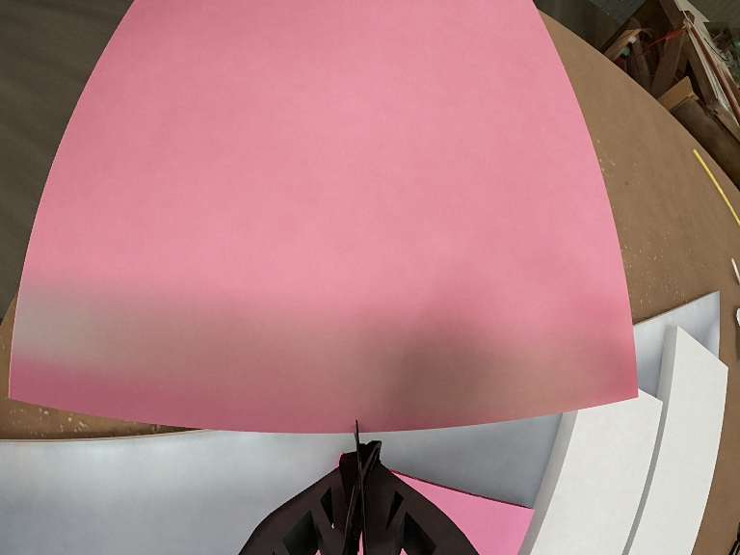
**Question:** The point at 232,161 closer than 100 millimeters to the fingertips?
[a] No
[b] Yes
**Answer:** b

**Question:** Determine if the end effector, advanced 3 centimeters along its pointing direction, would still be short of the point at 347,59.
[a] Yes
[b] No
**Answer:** a

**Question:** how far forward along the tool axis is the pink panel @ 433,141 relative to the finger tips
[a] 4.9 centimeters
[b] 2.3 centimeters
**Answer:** a

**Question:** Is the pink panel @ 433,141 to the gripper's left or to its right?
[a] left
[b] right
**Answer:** b

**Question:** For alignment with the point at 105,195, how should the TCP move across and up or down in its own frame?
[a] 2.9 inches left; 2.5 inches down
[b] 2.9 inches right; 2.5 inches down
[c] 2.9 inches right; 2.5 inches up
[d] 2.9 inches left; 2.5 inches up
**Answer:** d

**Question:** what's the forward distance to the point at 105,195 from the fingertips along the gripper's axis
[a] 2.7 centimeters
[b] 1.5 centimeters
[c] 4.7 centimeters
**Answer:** b

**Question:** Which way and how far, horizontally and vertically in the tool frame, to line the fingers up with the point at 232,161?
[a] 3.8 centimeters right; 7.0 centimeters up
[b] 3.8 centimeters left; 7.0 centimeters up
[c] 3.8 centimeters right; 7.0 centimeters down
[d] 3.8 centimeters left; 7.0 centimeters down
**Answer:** b

